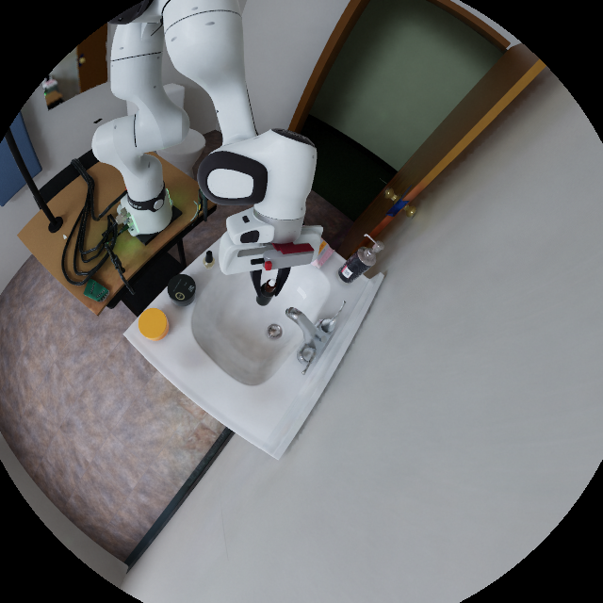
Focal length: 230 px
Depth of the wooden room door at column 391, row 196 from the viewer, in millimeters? 906
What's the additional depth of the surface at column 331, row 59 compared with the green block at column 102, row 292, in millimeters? 558
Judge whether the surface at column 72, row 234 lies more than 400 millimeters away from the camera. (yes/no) yes
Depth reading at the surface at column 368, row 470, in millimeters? 234
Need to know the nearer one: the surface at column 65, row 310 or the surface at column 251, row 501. surface at column 251, row 501
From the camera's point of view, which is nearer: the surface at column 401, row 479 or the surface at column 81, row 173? surface at column 401, row 479
